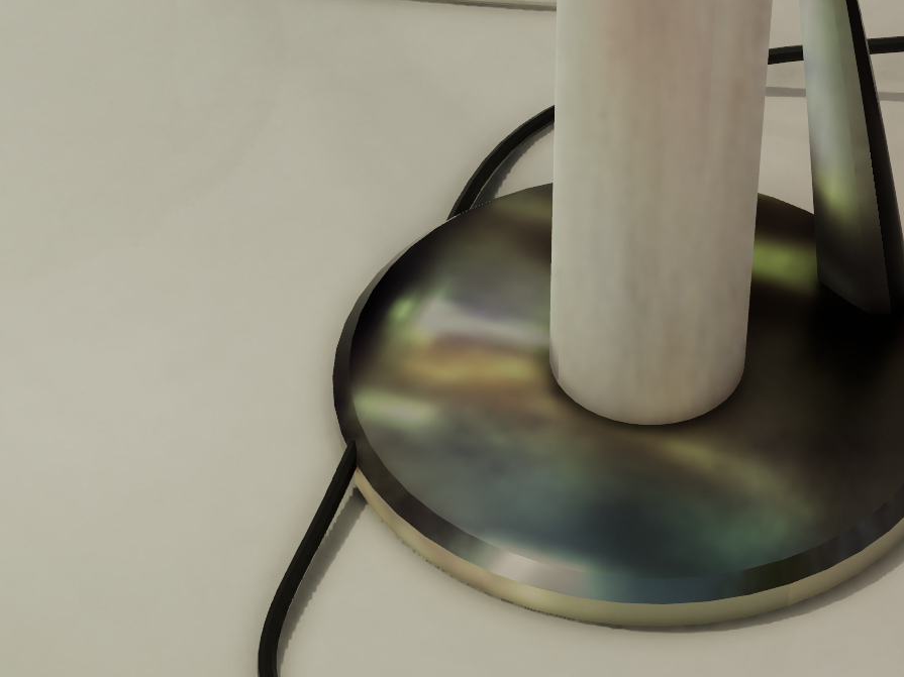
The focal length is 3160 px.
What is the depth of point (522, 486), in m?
0.900
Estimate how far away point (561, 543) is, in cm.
88.4
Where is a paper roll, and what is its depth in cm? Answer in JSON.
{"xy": [649, 172], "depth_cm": 85.7}
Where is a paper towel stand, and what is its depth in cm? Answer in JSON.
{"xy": [575, 486], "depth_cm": 90.1}
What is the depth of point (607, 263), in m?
0.882
